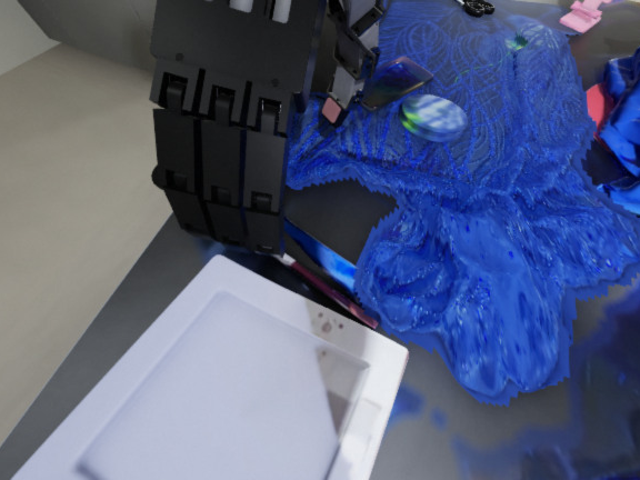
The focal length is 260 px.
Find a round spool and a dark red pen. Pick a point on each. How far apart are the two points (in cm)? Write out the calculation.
Round spool: at (429, 116), depth: about 41.5 cm
Dark red pen: at (315, 279), depth: about 28.8 cm
Gap in the image plane: about 29.5 cm
Depth gap = 41.5 - 28.8 = 12.7 cm
Total distance = sqrt(gap in the image plane^2 + depth gap^2) = sqrt(29.5^2 + 12.7^2) = 32.1 cm
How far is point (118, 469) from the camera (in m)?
0.144
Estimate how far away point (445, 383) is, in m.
0.260
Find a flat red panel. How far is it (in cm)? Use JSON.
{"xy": [598, 101], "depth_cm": 50.4}
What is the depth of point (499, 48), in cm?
54.0
